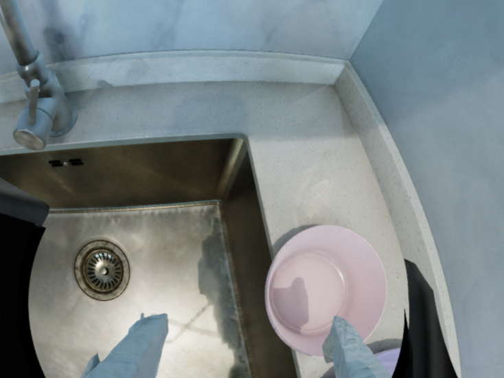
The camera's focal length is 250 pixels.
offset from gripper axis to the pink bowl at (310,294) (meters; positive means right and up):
0.060, -0.047
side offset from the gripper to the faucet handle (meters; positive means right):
-0.220
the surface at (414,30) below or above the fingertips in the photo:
above
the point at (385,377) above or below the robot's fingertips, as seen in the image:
below
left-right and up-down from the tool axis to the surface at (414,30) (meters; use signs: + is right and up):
0.196, 0.237
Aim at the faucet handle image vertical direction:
up
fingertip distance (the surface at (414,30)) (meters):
0.334
